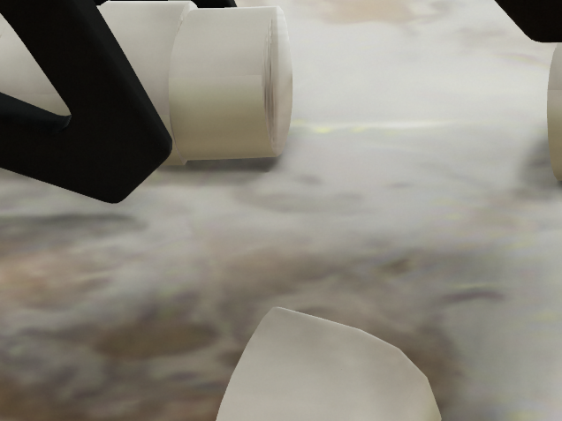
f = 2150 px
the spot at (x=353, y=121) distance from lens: 36 cm
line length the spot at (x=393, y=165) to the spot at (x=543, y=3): 9 cm
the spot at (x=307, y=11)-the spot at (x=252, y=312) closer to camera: the spot at (x=252, y=312)
